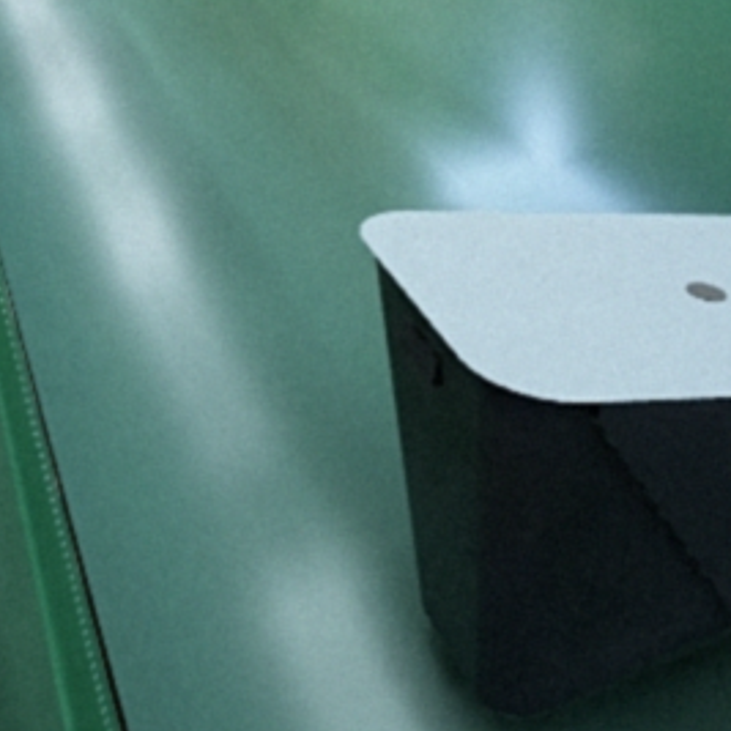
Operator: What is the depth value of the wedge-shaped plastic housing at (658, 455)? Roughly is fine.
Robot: approx. 14 centimeters
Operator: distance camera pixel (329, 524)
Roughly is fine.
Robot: approx. 19 centimeters
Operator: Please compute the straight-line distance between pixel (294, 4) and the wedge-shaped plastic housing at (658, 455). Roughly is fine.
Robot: approx. 25 centimeters
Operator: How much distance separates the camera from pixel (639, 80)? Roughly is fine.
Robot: approx. 29 centimeters
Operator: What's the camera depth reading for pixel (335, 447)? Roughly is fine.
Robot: approx. 21 centimeters
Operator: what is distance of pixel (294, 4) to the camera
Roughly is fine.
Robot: approx. 36 centimeters
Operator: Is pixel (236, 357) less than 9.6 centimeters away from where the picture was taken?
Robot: no
